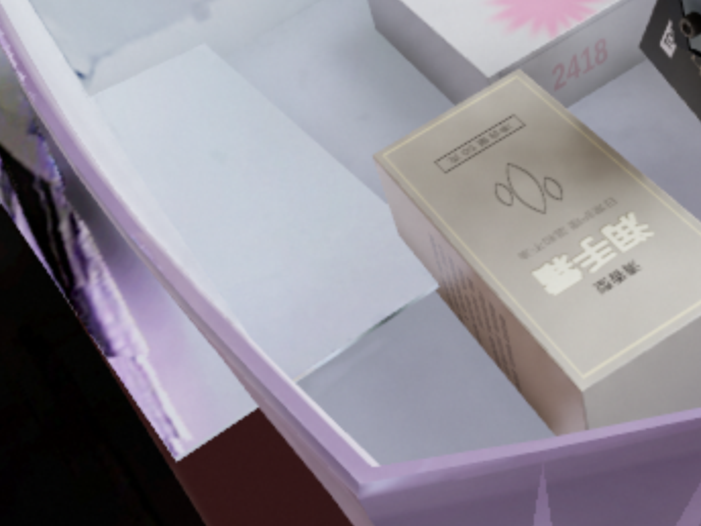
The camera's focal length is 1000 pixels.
* **est. distance the beige box near (622, 317) to the spot at (396, 335) (centimetres):** 8.3
* **camera-to-beige box near (622, 317) distance (centimetres):** 22.8
* **viewer distance to the spot at (418, 317) (centimetres):** 29.7
* **depth of the spot at (673, 147) (centimetres):** 30.9
* **measured distance the spot at (418, 317) to the spot at (475, 370) (centimetres):** 2.6
* **Euclidean distance the spot at (241, 353) to the spot at (673, 147) (centimetres):** 20.9
* **the spot at (604, 147) camera depth (centimetres):** 26.0
